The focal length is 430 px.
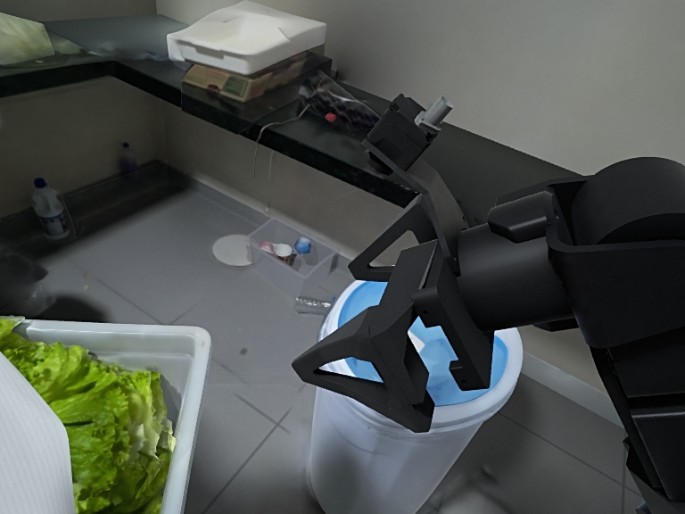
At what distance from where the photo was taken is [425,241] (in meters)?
0.296

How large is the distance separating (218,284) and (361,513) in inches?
48.81

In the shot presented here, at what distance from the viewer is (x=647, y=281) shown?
6.63 inches

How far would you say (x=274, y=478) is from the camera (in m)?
1.443

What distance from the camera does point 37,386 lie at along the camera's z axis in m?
0.426

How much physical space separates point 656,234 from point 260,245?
2.015 meters

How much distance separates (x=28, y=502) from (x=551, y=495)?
5.783 ft

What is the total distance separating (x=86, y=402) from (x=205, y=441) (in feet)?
3.909

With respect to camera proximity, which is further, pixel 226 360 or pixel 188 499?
pixel 226 360

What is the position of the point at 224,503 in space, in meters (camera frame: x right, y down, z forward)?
(-0.371, 0.775, 1.356)

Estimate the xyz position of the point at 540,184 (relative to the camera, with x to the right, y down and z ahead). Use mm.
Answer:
(106, -39, 231)

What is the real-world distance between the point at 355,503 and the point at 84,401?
996 millimetres

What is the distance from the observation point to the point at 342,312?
103.3cm

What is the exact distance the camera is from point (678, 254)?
0.522 ft

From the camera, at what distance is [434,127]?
0.194m

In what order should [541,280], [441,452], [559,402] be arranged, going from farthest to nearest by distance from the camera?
1. [559,402]
2. [441,452]
3. [541,280]

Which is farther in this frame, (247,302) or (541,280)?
(247,302)

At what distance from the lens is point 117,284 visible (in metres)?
1.978

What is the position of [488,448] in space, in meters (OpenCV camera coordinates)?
(0.567, 0.743, 1.677)

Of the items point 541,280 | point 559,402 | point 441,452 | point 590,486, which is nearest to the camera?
point 541,280

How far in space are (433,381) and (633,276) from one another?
79.1cm

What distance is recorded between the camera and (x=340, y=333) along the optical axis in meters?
0.210

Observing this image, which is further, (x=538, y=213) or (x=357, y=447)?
(x=357, y=447)
